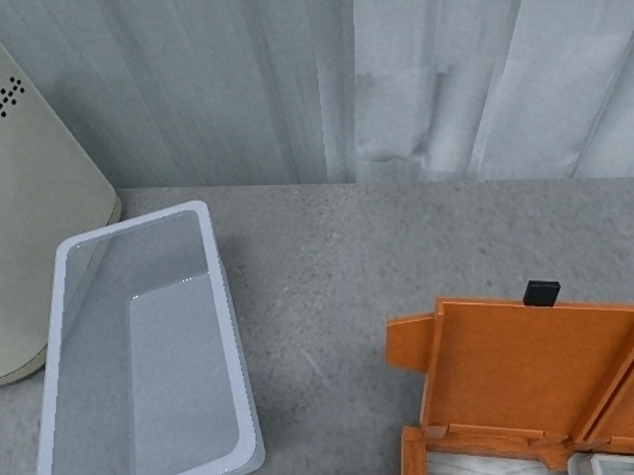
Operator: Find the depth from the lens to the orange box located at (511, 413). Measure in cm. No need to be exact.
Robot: 17
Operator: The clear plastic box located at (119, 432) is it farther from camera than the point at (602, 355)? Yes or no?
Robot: Yes
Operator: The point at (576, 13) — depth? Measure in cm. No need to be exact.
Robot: 26
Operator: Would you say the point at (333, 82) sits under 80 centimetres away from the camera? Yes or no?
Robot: Yes
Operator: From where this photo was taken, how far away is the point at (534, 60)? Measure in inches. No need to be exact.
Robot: 11
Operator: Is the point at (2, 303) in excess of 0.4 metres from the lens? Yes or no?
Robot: No
